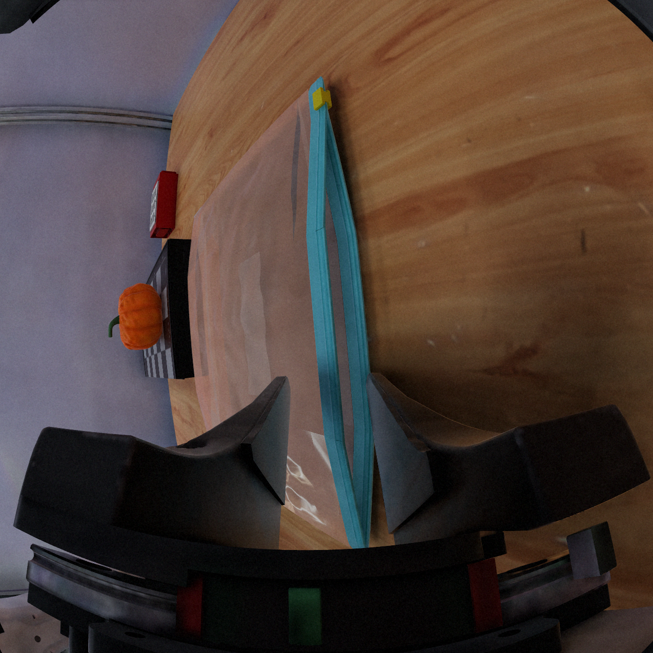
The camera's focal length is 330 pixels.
Depth reading at the orange pumpkin at x=139, y=302 (cm)? Format: JSON
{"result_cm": 33.4}
please estimate depth for point x=417, y=413
Answer in cm. Format: JSON
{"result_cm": 9.0}
depth of point x=570, y=230
Answer in cm. Format: JSON
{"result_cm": 8.0}
i need the depth for point x=410, y=2
Answer in cm. Format: JSON
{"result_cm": 10.8}
point x=491, y=205 vs point x=605, y=312, which is further away
Format: JSON
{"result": "point x=491, y=205"}
Estimate the distance between the camera and point x=481, y=303. Answer in cm. Format: JSON
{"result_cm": 10.8}
